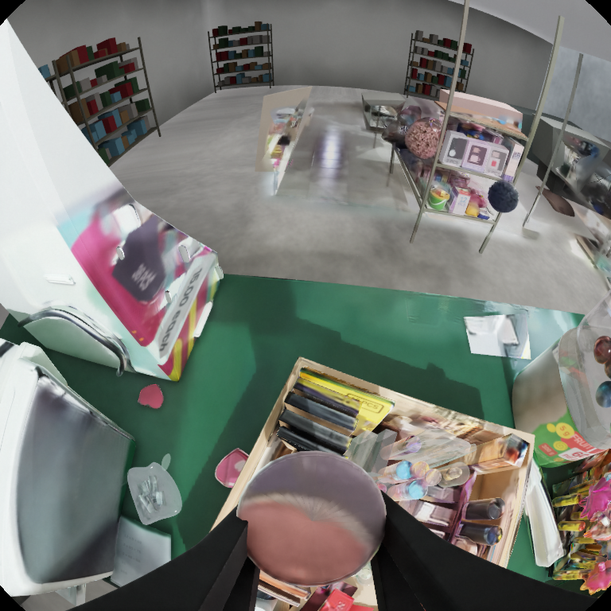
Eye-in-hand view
Please compare the yellow card @ column 379, row 409 and the spot at column 175, row 278 and say which is nearer to the camera.

The yellow card @ column 379, row 409

Tell me the distance from the viewpoint to the spot at column 58, row 348. Answer in cm.

Roughly 34.0 centimeters

Report the point-to-point distance between the spot at column 86, row 169 and the yellow card @ column 379, row 409. Answer in cm.

Roughly 28.6 centimeters

Let me know the depth of the pink bottle @ column 303, row 501. Answer in cm.

Roughly 5.5 centimeters

How far from the camera would you say the white slip @ column 492, row 334 is? Answer in cm.

Roughly 37.4 centimeters

please estimate depth for the spot at column 297, row 437
Answer in cm.

Roughly 19.3 centimeters

How far from the camera would you say the spot at column 44, row 437 is? Answer in cm.

Roughly 14.3 centimeters

Relative to the camera, is the spot at column 317, row 406 nearer than the spot at column 547, row 359? Return a boolean.

True

